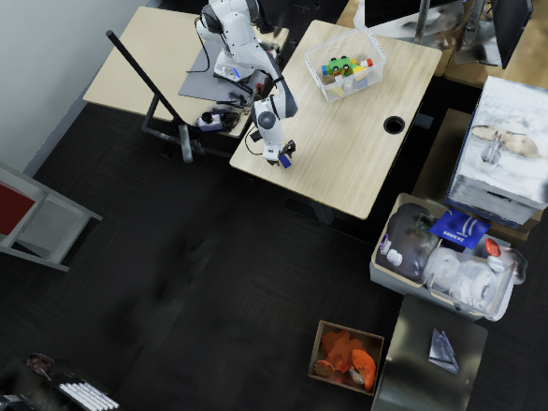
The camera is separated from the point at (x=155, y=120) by 327 cm.
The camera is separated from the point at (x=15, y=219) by 250 cm.
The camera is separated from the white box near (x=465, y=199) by 171 cm.
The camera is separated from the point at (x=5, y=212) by 242 cm.
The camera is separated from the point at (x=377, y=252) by 200 cm.
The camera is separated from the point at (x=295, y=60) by 206 cm.
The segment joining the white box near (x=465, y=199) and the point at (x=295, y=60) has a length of 105 cm.
